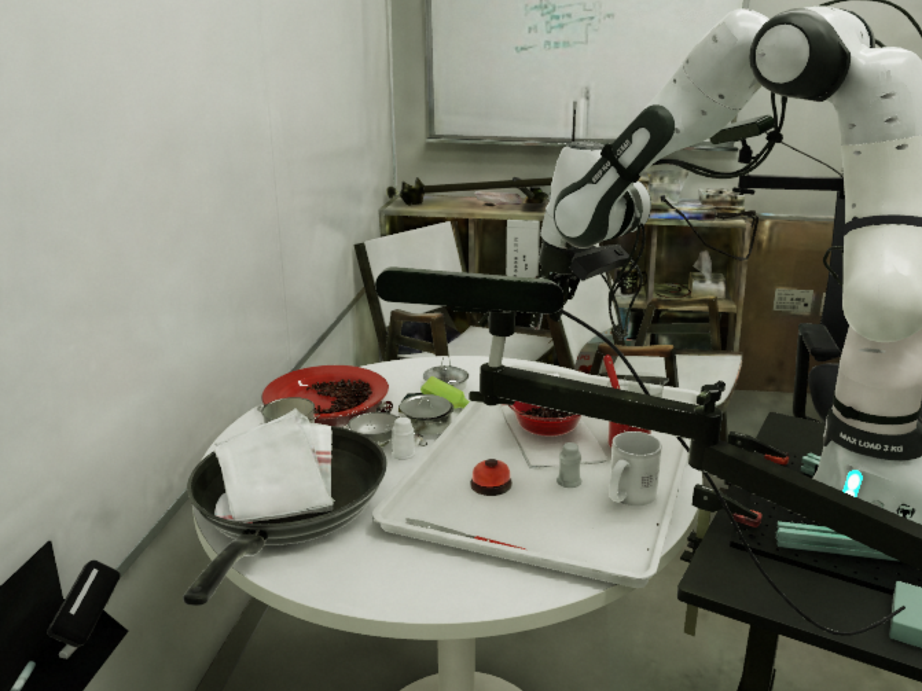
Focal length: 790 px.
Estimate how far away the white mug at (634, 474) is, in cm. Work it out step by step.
True size ≈ 12.4 cm
Endpoints: (632, 505), (638, 431)
Size in pixels = √((638 - 632)² + (505 - 431)²) = 74 px
Depth = focal length · true size / size in pixels = 790 · 12.4 / 74 = 132.4 cm
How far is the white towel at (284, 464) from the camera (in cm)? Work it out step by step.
True size ≈ 16.9 cm
Endpoints: (221, 467), (331, 463)
Size in pixels = √((331 - 221)² + (467 - 463)²) = 110 px
Depth = focal length · true size / size in pixels = 790 · 16.9 / 110 = 121.4 cm
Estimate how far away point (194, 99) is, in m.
1.579
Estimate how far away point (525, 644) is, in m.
2.005
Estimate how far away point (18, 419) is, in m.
1.117
